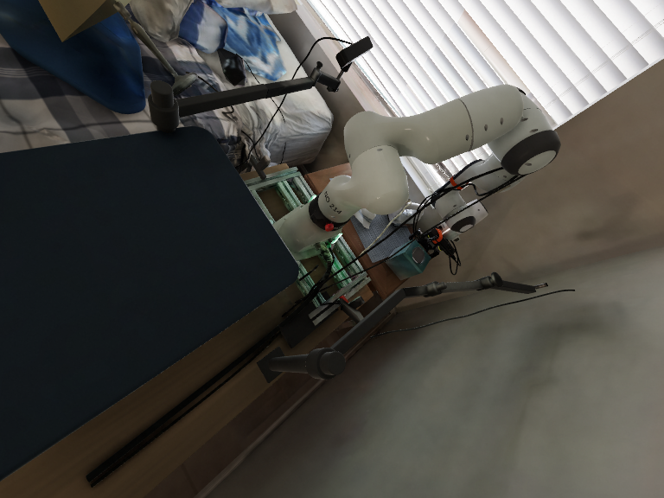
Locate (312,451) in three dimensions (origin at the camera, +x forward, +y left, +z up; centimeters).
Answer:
(83.8, 6.6, -68.9)

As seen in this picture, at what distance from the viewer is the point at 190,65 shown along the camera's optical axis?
39.55 inches

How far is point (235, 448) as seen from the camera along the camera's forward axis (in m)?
1.108

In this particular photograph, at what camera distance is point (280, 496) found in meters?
0.726

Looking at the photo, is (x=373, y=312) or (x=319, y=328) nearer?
(x=373, y=312)

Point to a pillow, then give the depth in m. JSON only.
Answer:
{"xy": [201, 16], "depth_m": 1.018}

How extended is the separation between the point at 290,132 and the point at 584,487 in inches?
53.52

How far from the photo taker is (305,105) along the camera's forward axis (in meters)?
1.268

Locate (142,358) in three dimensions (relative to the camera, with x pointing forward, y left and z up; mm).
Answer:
(342, 263, -152)

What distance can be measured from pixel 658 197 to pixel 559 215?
224 mm

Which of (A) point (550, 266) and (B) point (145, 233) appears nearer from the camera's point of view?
(B) point (145, 233)

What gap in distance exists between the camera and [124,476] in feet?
1.521

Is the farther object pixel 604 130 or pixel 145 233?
pixel 604 130

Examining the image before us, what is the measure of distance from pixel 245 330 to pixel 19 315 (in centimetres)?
40.8

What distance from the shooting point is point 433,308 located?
1.433 meters

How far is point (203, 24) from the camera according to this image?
1.029m

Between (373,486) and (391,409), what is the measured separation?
9.69 inches

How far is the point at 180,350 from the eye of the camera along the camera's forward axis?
14.37 inches
